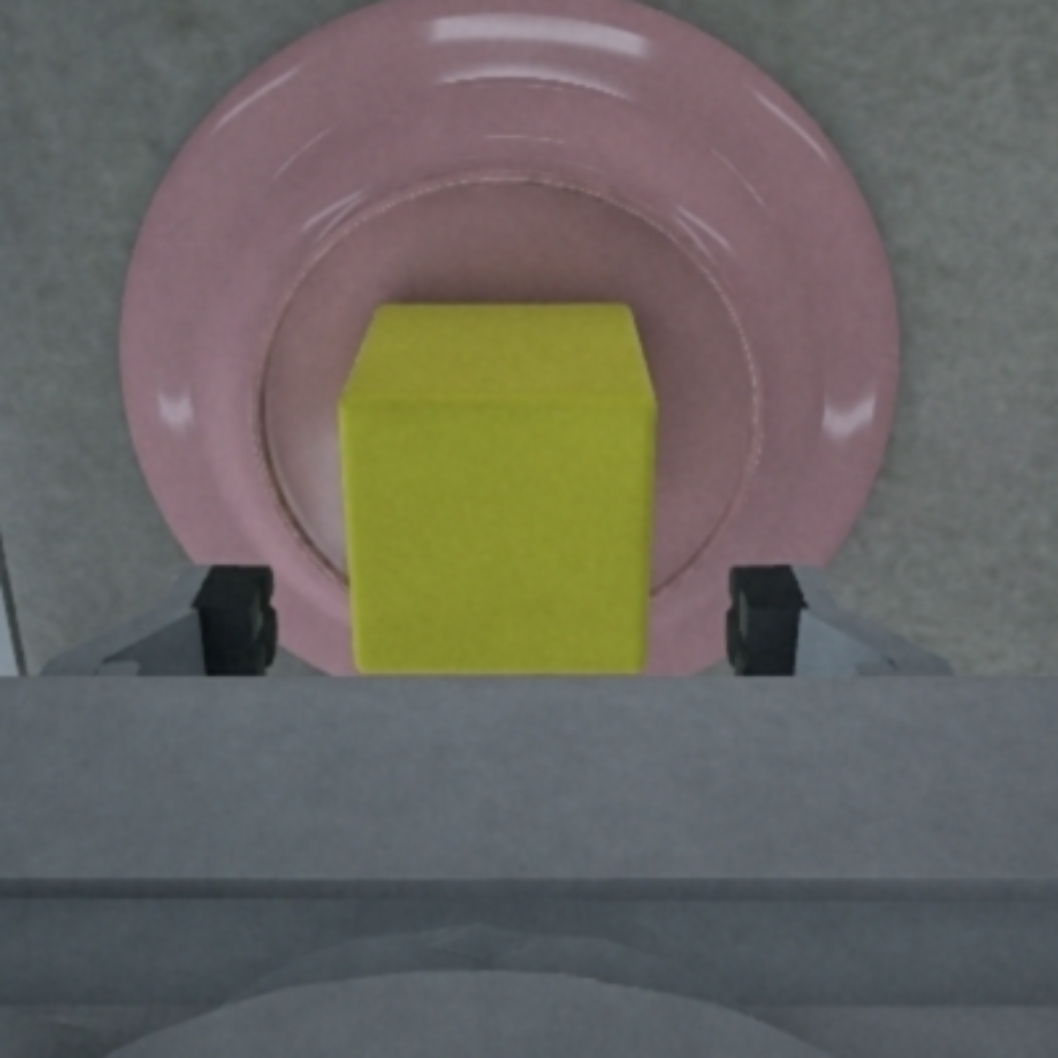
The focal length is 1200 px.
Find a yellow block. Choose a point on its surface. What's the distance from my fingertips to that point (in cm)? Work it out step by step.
Where the fingertips would meet: at (501, 597), depth ≈ 20.9 cm
Yellow block: at (478, 497), depth ≈ 22.6 cm
Ahead = object depth - fingertip depth = 22.6 - 20.9 = 1.7 cm
Right of the fingertips ≈ -0.5 cm
Down from the fingertips ≈ -1.6 cm
Distance = sqrt(ahead^2 + right^2 + down^2) = sqrt(1.7^2 + (-0.5)^2 + (-1.6)^2) = 2.4 cm
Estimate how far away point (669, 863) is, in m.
0.123
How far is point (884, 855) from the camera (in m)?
0.124
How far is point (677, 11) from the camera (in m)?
0.275
